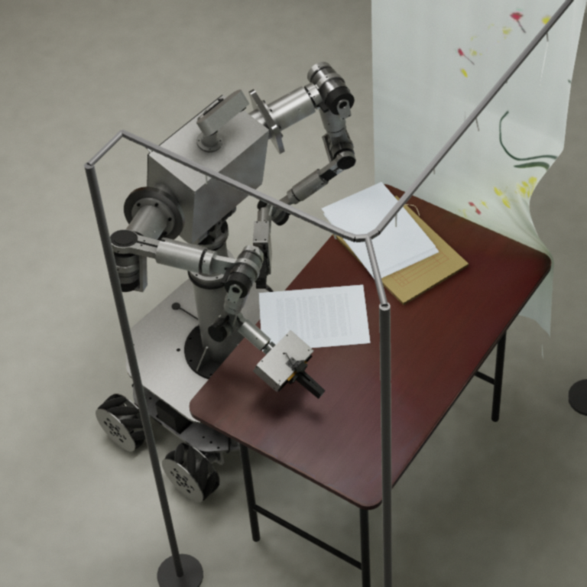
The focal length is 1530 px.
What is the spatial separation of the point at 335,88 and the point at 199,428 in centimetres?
123.2

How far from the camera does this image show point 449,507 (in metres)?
4.727

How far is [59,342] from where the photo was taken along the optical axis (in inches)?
205.76

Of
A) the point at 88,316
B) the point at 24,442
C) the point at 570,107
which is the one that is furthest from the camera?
the point at 570,107

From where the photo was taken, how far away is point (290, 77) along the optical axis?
19.719 ft

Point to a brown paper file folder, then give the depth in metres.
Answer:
[422,282], 4.331 metres

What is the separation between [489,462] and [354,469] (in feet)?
3.227

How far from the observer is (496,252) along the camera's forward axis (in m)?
4.403

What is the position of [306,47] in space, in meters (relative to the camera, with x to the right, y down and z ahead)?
(0.053, -0.981, 6.117)

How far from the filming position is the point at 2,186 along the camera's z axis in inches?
224.99

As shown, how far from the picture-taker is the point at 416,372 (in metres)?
4.146

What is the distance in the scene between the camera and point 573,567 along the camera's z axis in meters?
4.573

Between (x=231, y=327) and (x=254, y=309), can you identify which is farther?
(x=254, y=309)

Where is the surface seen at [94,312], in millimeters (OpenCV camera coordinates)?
(-689, 65, 5302)

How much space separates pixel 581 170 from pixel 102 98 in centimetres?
186.5

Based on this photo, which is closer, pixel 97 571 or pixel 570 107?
pixel 97 571

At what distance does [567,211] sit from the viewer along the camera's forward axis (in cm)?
548.4

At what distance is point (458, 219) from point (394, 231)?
19.9 cm
